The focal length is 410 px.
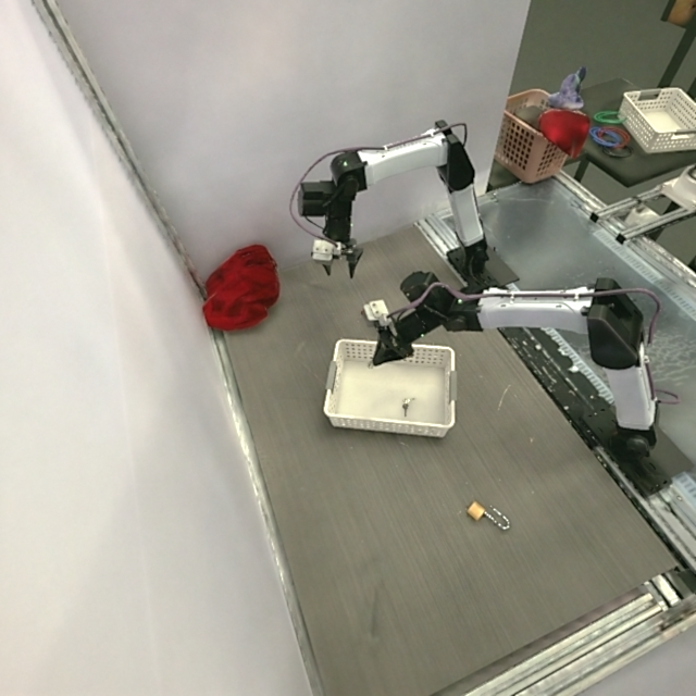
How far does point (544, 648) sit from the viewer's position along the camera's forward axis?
2.531ft

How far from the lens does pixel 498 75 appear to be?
1.14 m

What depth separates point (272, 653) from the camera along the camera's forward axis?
595 mm

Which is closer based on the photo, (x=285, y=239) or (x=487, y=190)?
(x=285, y=239)

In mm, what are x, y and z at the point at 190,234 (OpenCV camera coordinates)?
(-427, -309, 1124)

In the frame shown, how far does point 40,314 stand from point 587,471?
3.299 ft

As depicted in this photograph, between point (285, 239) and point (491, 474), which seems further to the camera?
point (285, 239)

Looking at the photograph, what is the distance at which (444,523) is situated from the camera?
0.87 m

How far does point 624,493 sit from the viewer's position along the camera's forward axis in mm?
898

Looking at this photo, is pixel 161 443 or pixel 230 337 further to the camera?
pixel 230 337

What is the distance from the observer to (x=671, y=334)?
3.543ft

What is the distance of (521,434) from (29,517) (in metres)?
0.94

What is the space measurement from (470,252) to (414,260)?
0.687 feet

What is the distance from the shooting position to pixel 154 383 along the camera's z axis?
0.54 meters

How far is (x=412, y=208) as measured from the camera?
1.35 meters

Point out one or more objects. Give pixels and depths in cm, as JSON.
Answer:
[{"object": "red cloth", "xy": [232, 309], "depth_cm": 115.9}, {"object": "clothes", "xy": [569, 132], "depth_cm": 126.7}, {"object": "salmon basket", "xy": [538, 139], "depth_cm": 133.0}, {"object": "white plastic basket", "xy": [383, 405], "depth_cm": 102.5}]

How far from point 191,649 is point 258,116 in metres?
1.00

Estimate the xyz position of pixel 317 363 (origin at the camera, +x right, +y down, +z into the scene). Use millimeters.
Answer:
(-83, 42, 1110)
